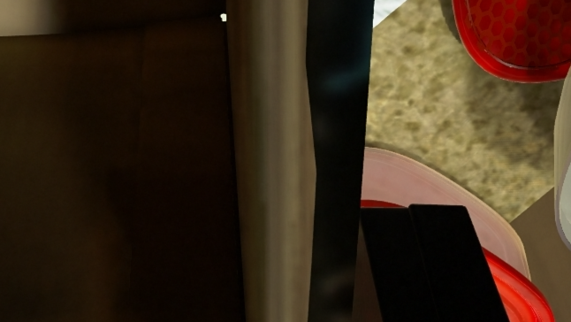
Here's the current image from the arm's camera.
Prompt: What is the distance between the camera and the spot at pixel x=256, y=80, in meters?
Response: 0.222 meters.

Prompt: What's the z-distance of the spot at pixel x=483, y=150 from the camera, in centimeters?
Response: 50.4 centimeters.

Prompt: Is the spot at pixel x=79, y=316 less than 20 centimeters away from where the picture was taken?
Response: Nope.

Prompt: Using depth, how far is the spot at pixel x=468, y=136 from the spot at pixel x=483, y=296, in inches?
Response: 15.8 inches.

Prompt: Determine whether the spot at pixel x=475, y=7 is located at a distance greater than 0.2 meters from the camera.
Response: Yep.

